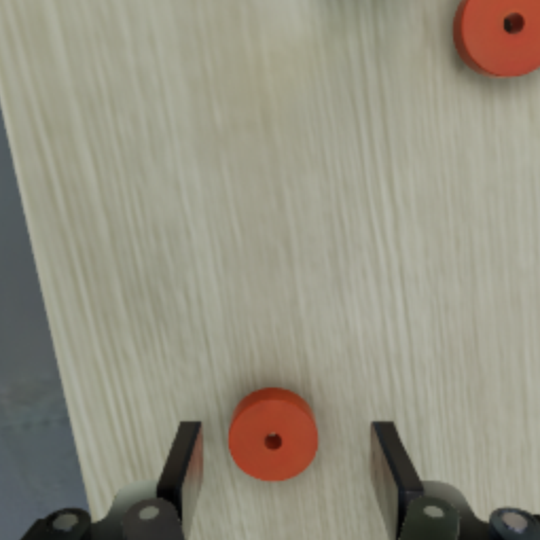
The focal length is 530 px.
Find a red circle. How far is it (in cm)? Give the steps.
Pixel: (289, 428)
Edge pixels: (273, 387), (273, 480)
Apparent size = 480 − 387 = 93 px
True size ≈ 3.7 cm
Depth = focal length × true size / apparent size = 530 × 3.7 / 93 = 21.1 cm
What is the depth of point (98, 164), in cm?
20.3
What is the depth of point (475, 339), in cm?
21.6
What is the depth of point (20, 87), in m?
0.198
